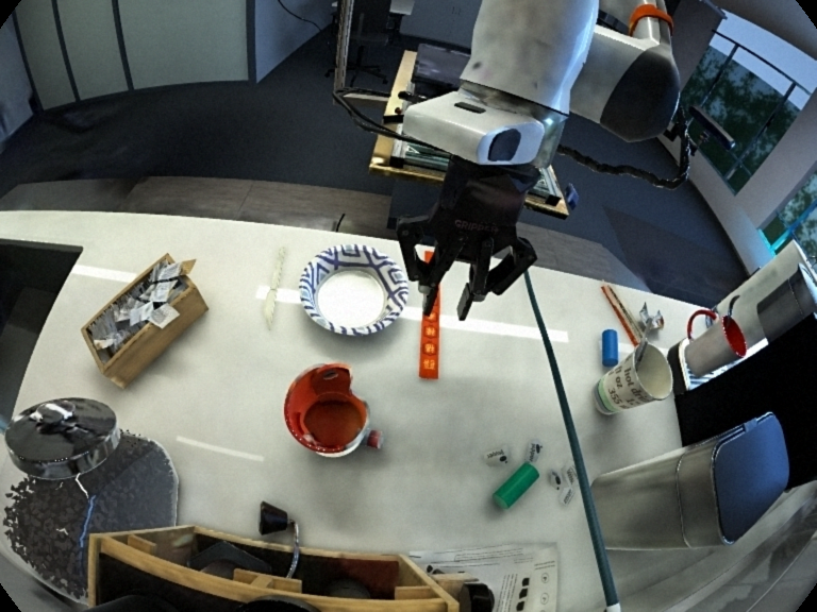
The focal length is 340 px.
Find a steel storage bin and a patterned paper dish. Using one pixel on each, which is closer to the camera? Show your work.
Steel storage bin: pixel (632, 512), depth ≈ 30.1 cm
Patterned paper dish: pixel (365, 304), depth ≈ 49.1 cm
Depths: 30.1 < 49.1
Answer: steel storage bin
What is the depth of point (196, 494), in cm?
30.7
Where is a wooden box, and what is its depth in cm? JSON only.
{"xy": [111, 366], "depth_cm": 30.6}
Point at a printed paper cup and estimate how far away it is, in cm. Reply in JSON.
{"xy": [607, 393], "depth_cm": 43.7}
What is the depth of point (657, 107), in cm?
19.2
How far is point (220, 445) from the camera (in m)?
0.347
